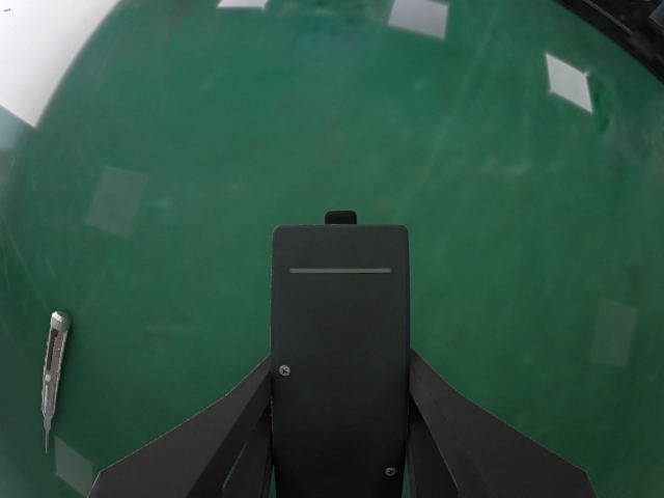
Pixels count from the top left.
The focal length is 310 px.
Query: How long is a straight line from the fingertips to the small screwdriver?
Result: Something like 207 mm.
